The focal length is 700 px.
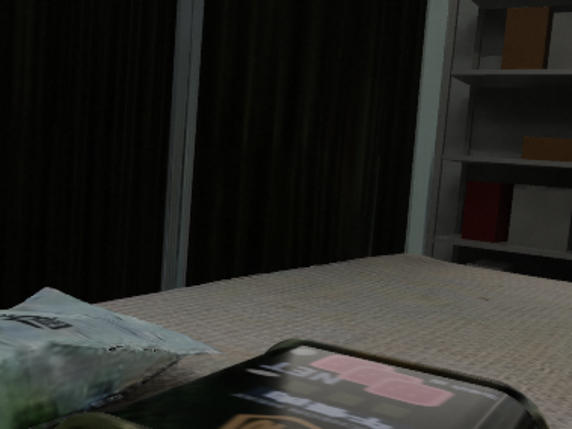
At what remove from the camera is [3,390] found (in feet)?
0.785

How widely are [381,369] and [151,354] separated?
0.121 metres

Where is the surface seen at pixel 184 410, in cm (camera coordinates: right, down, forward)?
(-2.2, 4.3, 14.9)

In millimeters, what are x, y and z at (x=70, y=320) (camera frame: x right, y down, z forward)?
(-92, 45, 290)

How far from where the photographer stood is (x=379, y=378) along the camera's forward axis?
0.613ft

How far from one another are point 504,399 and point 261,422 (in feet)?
0.232

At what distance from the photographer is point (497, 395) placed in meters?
0.183

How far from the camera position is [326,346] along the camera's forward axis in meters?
0.211

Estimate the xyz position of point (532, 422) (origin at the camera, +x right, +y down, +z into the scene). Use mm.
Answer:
(63, 53, 180)

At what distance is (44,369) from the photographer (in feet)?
0.830

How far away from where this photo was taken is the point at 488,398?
7.03 inches

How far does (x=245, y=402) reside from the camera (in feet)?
0.518

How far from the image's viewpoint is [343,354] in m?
0.208

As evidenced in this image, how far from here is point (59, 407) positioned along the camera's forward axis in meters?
0.255
